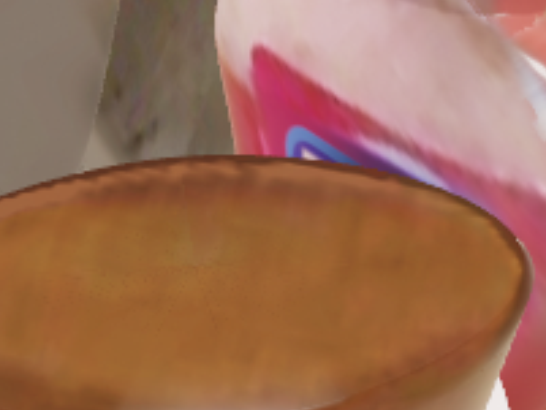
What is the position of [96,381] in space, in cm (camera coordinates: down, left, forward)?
(1.7, 1.7, 10.8)

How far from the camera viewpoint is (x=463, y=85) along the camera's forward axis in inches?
7.12

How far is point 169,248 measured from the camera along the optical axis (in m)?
0.117

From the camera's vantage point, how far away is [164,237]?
4.64 inches

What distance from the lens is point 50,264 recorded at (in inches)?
4.52

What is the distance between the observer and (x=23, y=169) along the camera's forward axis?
1.582 feet

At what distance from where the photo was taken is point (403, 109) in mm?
189

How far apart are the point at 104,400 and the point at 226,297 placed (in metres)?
0.016

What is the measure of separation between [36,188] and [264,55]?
3.56 inches

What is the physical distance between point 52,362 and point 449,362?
39 millimetres

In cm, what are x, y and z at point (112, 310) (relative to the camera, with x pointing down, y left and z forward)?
(1.1, 1.6, 11.2)

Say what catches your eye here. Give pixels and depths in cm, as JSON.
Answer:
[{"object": "white bottle", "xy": [243, 332], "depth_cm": 11.1}]

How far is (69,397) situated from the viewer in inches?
4.20

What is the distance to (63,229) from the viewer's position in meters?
0.118
